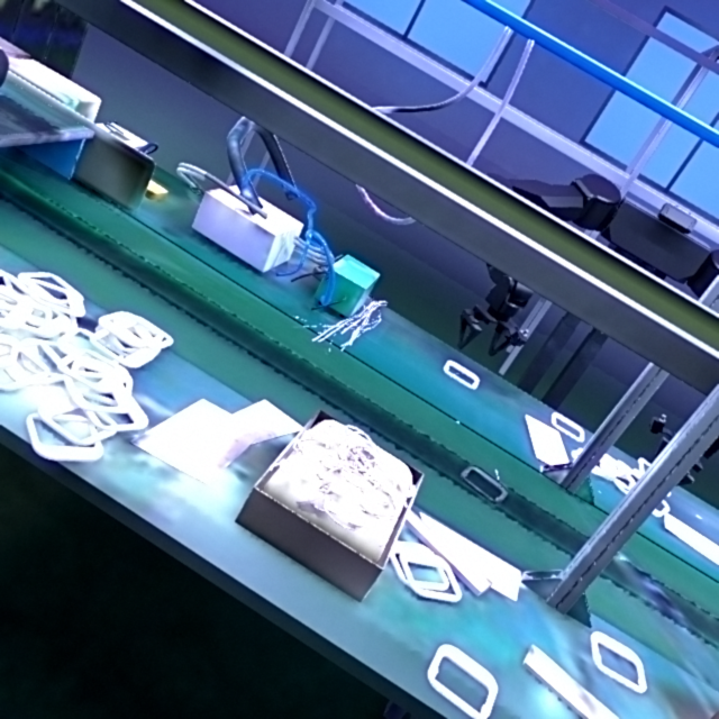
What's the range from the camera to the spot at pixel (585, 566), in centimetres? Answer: Depth: 118.7 centimetres.
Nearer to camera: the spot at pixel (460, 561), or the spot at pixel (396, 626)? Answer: Going with the spot at pixel (396, 626).
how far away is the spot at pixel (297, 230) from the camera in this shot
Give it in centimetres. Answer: Approximately 186.9 centimetres.
